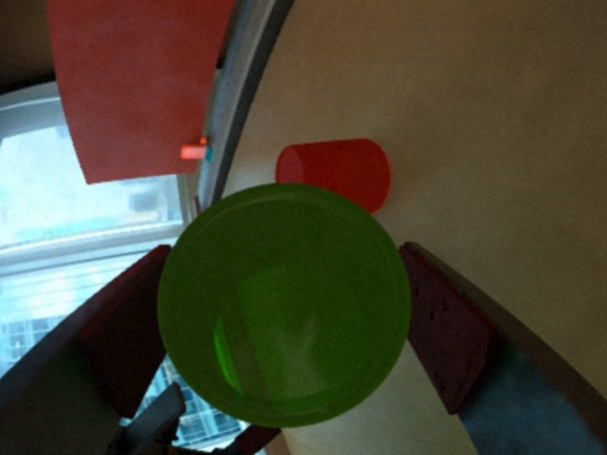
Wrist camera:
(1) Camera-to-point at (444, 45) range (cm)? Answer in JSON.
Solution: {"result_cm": 16.1}
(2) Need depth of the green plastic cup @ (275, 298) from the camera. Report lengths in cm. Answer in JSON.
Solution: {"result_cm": 5.2}
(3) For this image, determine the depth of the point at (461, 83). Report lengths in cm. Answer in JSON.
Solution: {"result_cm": 15.9}
